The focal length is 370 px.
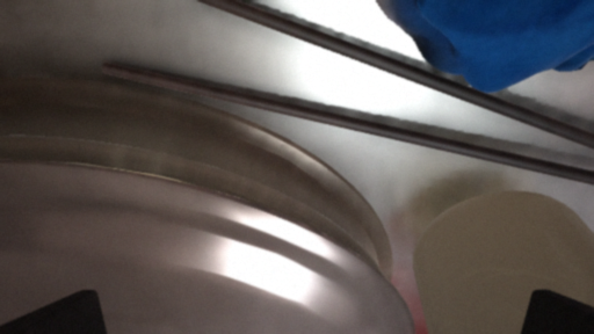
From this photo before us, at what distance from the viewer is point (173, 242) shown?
0.168 metres

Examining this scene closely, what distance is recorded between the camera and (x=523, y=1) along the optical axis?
0.119m

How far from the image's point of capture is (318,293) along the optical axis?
0.201 meters

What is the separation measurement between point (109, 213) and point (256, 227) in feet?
0.210

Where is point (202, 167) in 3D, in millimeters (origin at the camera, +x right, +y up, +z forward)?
(-44, 0, 170)

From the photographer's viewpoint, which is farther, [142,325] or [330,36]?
[142,325]

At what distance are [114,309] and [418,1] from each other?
0.201 m

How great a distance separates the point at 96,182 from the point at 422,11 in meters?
0.140

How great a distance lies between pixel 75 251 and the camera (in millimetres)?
163

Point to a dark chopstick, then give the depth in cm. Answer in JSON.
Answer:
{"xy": [276, 20], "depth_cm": 15.5}

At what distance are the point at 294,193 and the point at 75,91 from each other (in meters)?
0.120

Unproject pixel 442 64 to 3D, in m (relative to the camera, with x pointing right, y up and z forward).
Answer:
(0.062, 0.044, 0.156)

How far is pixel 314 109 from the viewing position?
18.9 cm

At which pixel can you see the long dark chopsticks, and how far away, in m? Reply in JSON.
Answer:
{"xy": [218, 91], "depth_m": 0.178}

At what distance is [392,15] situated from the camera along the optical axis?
13.9 cm

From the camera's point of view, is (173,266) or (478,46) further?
(173,266)

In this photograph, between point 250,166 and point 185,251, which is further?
point 250,166

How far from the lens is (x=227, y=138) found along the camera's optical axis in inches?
7.84

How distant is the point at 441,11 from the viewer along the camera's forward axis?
0.395 ft
